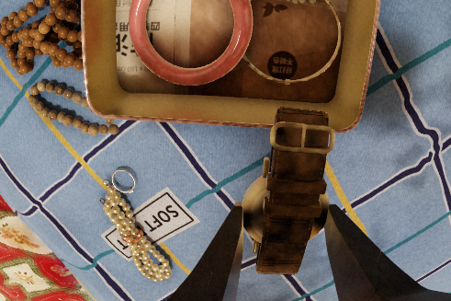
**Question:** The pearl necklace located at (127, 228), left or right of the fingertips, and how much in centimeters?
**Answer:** Maybe 11.9 cm to the left.

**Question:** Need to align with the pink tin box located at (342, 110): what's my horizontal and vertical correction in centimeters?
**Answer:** Adjust 4.4 cm to the right and 1.8 cm up.

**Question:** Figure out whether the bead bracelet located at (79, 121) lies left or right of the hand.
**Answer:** Should be left.

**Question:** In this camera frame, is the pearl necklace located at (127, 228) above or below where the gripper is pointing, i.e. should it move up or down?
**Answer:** Nudge it down.

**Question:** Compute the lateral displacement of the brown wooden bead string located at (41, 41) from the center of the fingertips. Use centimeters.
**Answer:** 15.3 cm to the left to line up with the brown wooden bead string located at (41, 41).

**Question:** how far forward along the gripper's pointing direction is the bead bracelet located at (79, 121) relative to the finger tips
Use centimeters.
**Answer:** Looks like 8.2 cm.

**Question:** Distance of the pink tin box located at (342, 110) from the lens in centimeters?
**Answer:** It's 17.3 cm away.

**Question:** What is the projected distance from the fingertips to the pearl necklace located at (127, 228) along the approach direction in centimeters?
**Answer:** Roughly 6.4 cm.

